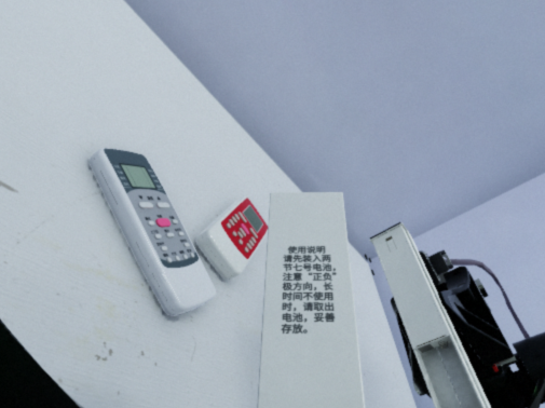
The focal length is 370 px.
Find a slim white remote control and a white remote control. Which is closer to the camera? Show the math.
Slim white remote control: at (414, 291), depth ≈ 24.3 cm
White remote control: at (123, 172), depth ≈ 27.4 cm
Comparison: 24.3 < 27.4
Answer: slim white remote control
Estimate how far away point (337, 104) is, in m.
0.627
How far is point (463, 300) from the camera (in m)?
0.314
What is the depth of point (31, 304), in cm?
19.2
